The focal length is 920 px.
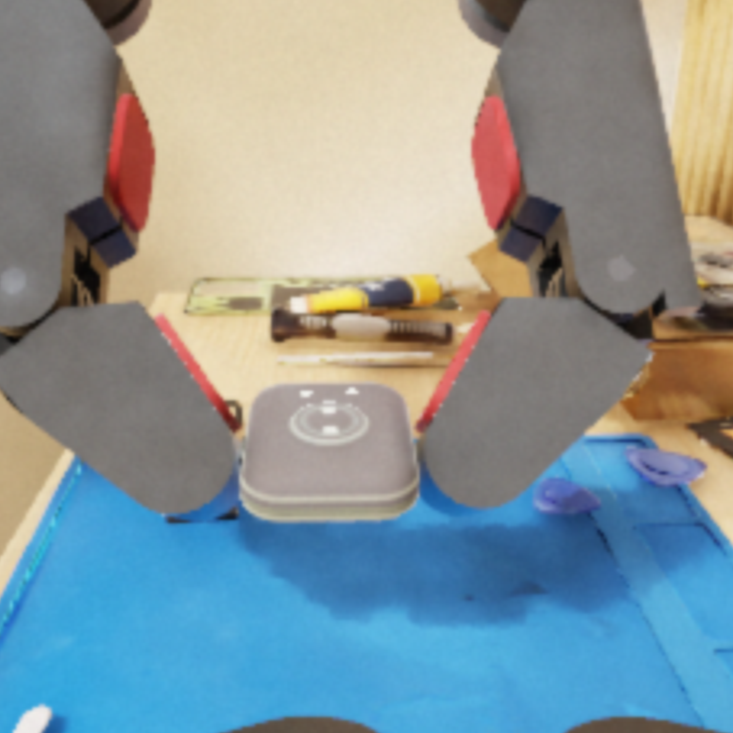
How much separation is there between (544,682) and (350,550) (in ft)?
0.262

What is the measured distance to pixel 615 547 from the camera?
0.293 meters

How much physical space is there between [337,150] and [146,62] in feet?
0.456

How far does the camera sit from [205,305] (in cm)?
52.7

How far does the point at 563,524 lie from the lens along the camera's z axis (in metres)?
0.308

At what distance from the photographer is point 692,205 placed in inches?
23.68

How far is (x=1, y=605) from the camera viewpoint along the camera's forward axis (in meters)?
0.264

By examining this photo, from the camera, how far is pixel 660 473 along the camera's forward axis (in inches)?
13.28

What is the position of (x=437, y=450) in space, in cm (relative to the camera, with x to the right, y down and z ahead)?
(1.6, 1.8, 19.9)

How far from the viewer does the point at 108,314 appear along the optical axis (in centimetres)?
20.2

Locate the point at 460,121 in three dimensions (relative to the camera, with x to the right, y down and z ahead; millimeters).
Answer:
(66, -170, 643)

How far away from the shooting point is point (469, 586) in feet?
0.904

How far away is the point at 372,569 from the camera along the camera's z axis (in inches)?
11.15

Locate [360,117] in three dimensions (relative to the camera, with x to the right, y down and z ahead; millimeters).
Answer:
(-4, -172, 640)
